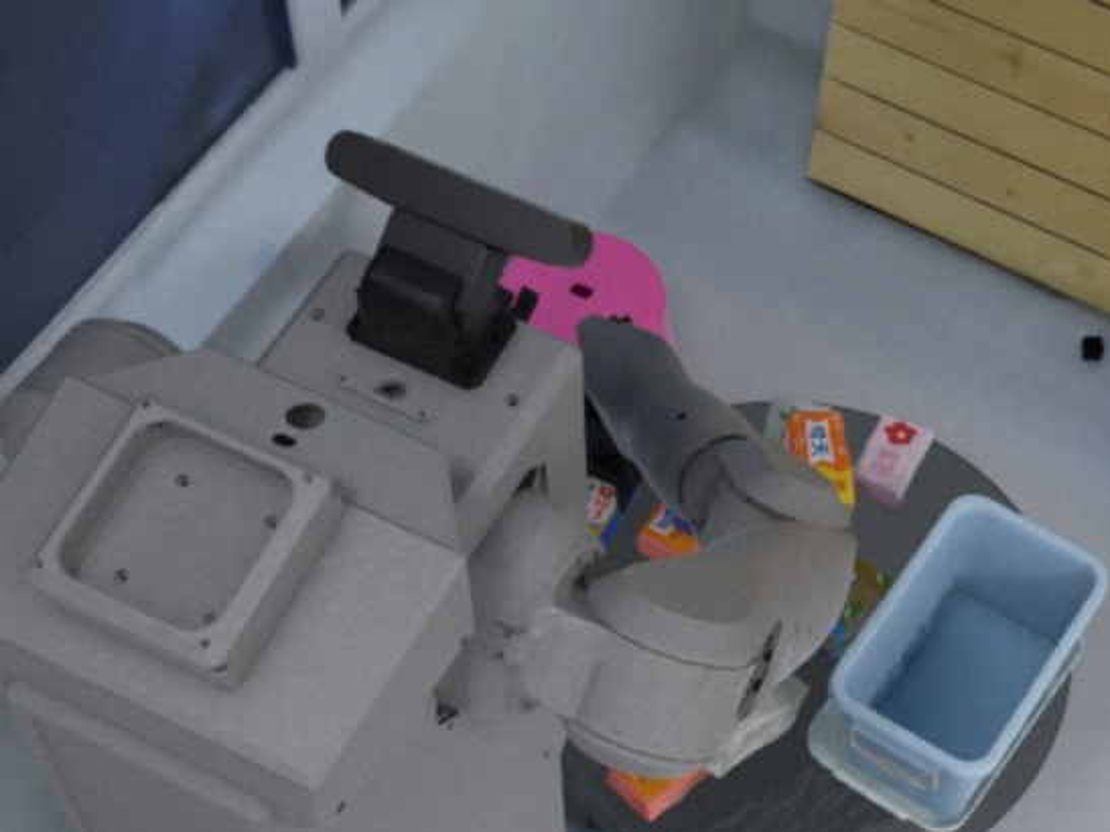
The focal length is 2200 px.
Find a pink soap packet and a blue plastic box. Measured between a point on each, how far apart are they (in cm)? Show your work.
Pink soap packet: at (881, 475), depth ≈ 243.2 cm
Blue plastic box: at (997, 597), depth ≈ 234.0 cm
Difference in the image plane ≈ 17.6 cm
Depth difference = 243.2 - 234.0 = 9.2 cm
Distance = √(difference in the image plane² + depth difference²) = √(17.6² + 9.2²) = 19.9 cm
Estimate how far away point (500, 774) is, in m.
1.672
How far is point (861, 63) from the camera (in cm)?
301.7
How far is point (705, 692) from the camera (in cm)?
139.9
